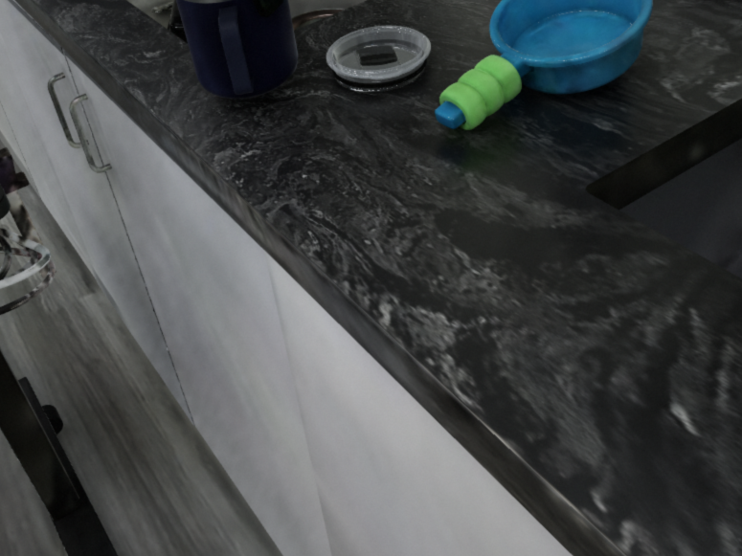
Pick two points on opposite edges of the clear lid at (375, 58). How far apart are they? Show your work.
Physical span ≈ 8.6 cm
Opposite edges: (326, 58), (427, 58)
Span in the image = 427 − 326 = 101 px
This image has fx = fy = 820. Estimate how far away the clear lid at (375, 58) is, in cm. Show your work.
Distance from the camera = focal length × physical span ÷ span in the image = 820 × 8.6 ÷ 101 = 69.8 cm
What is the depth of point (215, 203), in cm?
70.1
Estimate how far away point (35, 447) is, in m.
1.199
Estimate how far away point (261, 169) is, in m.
0.634
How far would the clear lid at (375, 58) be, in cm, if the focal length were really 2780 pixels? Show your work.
Distance from the camera = focal length × physical span ÷ span in the image = 2780 × 8.6 ÷ 101 = 236.7 cm
